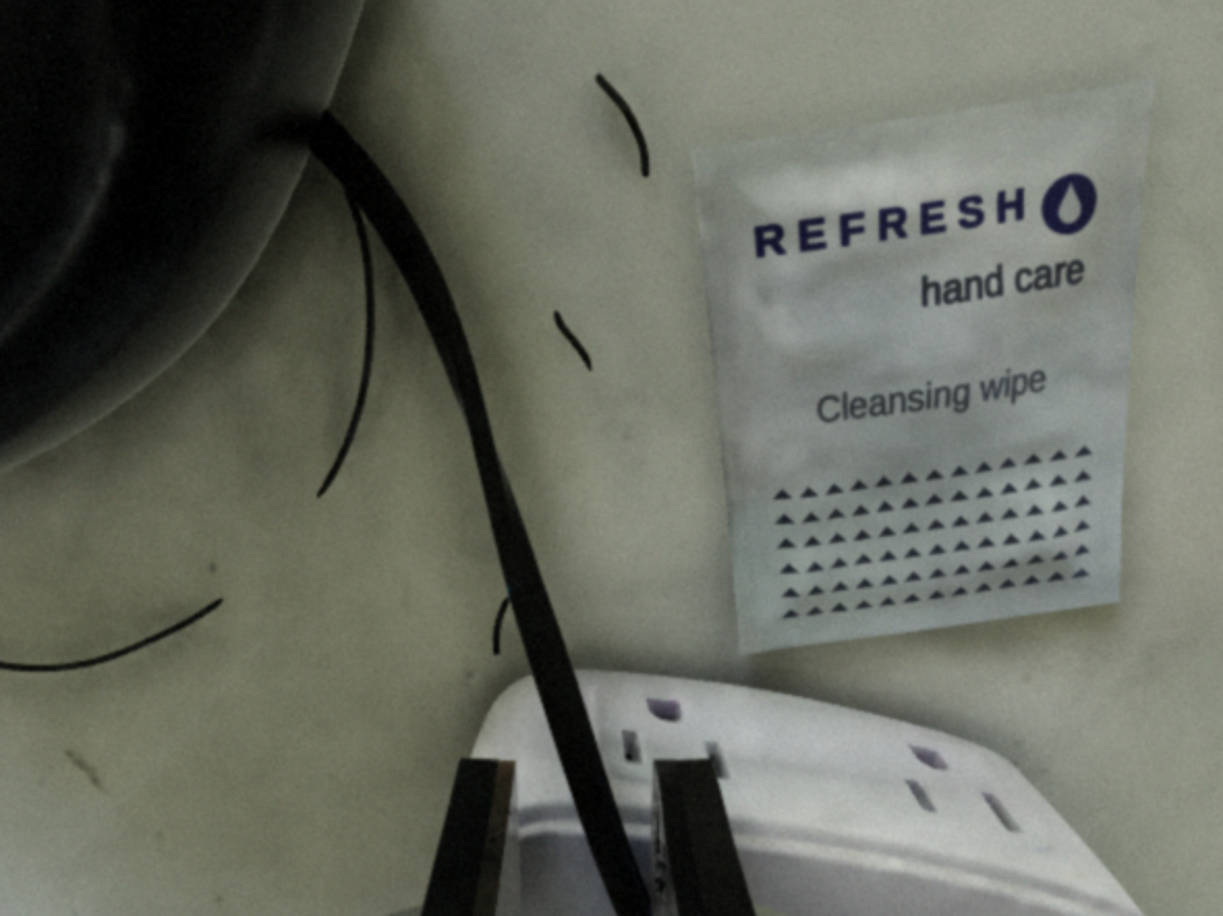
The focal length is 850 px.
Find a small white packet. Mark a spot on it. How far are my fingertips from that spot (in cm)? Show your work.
Where the fingertips would meet: pixel (585, 823), depth ≈ 10.8 cm
Small white packet: pixel (944, 417), depth ≈ 13.3 cm
Ahead = object depth - fingertip depth = 13.3 - 10.8 = 2.5 cm
Right of the fingertips ≈ 5.7 cm
Down from the fingertips ≈ -5.6 cm
Distance = √(ahead² + right² + down²) = √(2.5² + 5.7² + (-5.6)²) = 8.4 cm
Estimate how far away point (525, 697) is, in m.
0.141
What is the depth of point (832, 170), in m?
0.123
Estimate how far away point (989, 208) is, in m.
0.124
